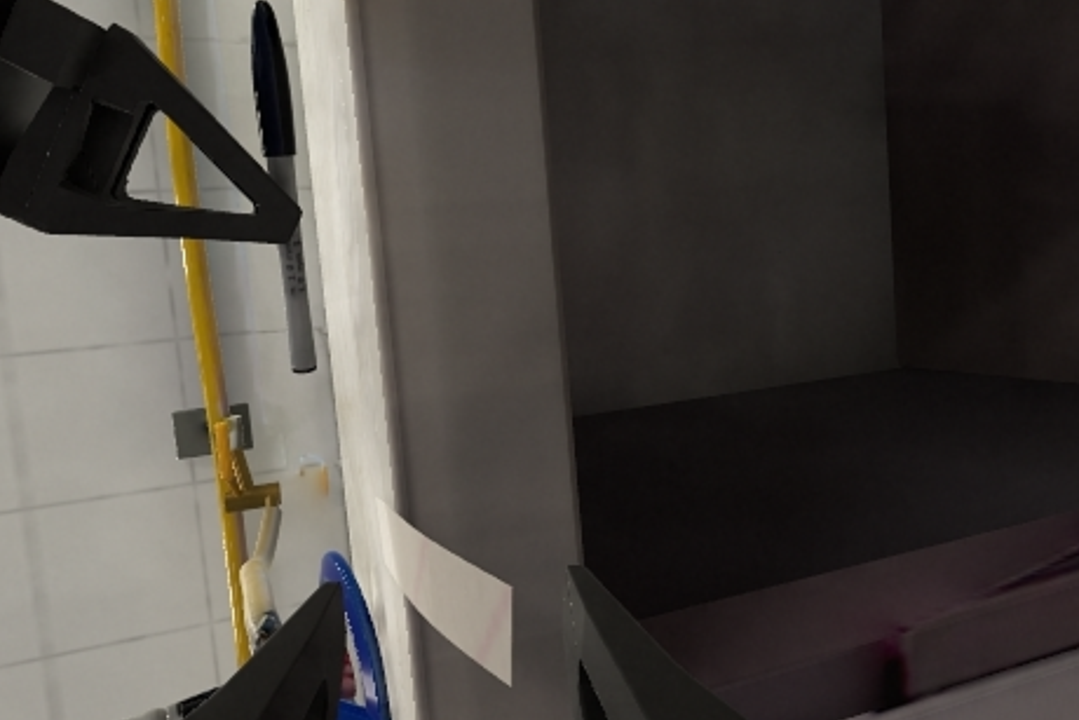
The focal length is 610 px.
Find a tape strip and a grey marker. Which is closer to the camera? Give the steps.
Tape strip: at (416, 568), depth: about 12.5 cm
Grey marker: at (296, 275), depth: about 23.9 cm
Depths: 12.5 < 23.9
Closer: tape strip
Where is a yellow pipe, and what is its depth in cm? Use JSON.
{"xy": [165, 3], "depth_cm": 60.2}
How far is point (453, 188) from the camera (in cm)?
13.8
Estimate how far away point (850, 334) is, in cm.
87.8
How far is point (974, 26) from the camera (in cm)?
75.2
